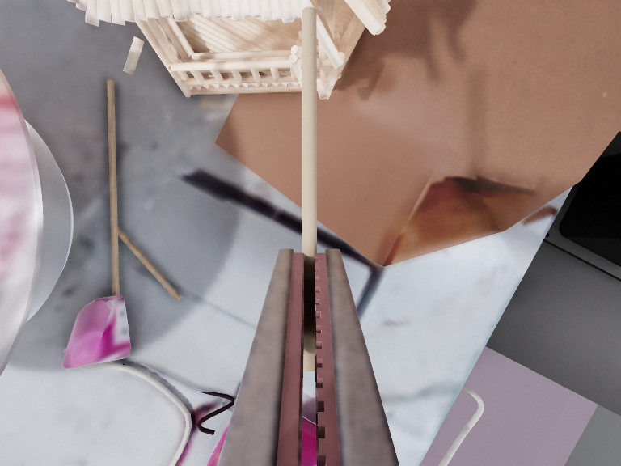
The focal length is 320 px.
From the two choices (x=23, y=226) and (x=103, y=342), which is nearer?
(x=23, y=226)

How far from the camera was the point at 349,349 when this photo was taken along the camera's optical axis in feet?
0.20

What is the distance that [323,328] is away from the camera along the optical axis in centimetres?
6.6

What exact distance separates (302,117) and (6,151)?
0.465 feet

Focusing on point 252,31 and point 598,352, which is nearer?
point 252,31

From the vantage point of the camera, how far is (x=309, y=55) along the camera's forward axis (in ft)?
0.30

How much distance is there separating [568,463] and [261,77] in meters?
1.22

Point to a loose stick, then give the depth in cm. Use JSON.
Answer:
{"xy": [116, 271], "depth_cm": 23.4}

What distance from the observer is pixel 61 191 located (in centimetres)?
20.9

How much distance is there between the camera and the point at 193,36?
8.93 inches

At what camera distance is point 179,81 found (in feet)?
0.71

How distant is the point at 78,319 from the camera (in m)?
0.22

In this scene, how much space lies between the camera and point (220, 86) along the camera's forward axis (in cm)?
23.0

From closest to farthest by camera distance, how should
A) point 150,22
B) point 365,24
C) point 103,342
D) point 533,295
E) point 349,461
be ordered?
1. point 349,461
2. point 365,24
3. point 150,22
4. point 103,342
5. point 533,295

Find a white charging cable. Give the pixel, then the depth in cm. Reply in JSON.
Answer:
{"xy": [141, 373], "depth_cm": 24.1}

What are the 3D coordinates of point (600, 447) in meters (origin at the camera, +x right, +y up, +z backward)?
(0.786, -0.582, -0.860)

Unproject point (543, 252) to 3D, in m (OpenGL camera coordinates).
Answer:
(0.381, -0.032, -0.518)

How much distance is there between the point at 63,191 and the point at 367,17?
21.4cm

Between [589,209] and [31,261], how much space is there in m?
0.62
